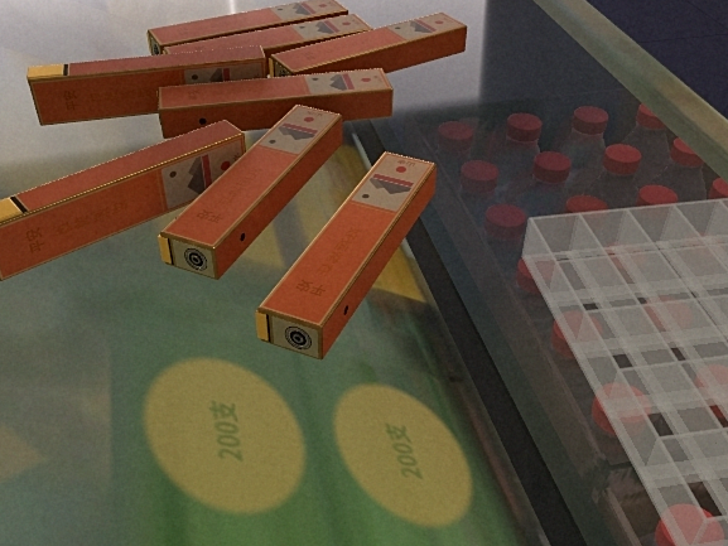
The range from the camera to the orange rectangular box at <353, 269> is 20.8 centimeters.
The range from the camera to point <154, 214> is 24.2 centimeters.
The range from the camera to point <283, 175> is 24.2 centimeters.
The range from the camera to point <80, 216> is 22.6 centimeters.
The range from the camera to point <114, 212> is 23.3 centimeters.
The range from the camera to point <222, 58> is 29.0 centimeters.
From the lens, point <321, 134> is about 26.1 centimeters away.
